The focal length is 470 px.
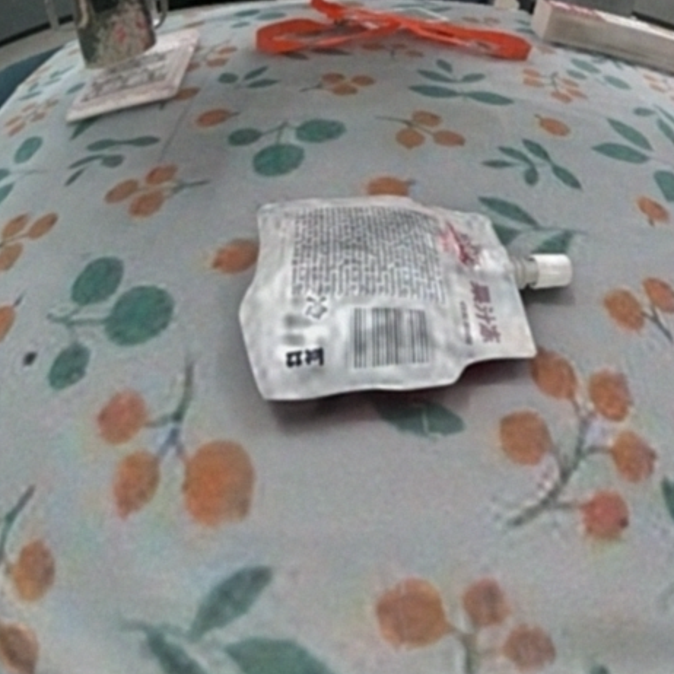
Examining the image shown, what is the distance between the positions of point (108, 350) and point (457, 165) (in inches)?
8.32

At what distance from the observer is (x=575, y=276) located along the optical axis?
208mm

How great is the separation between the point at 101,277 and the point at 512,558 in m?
0.222

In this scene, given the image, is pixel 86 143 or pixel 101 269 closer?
pixel 101 269

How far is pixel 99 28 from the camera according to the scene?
30.3 centimetres

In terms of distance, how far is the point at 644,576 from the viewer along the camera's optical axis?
126 mm

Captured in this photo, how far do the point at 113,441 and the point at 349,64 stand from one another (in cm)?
33.8

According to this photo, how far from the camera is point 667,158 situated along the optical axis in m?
0.281

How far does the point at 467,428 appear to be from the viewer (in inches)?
6.52

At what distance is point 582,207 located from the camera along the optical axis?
0.239 m

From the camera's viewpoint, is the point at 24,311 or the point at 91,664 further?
the point at 24,311

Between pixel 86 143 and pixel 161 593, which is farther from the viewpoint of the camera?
pixel 86 143

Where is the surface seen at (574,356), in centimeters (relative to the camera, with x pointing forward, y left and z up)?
(18.1, -9.9, -0.7)

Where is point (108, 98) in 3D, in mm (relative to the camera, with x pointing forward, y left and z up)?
(328, 192, 196)

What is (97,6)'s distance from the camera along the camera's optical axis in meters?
0.278

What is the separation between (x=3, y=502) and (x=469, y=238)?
23.2 cm

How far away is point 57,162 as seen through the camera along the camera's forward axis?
0.296 metres
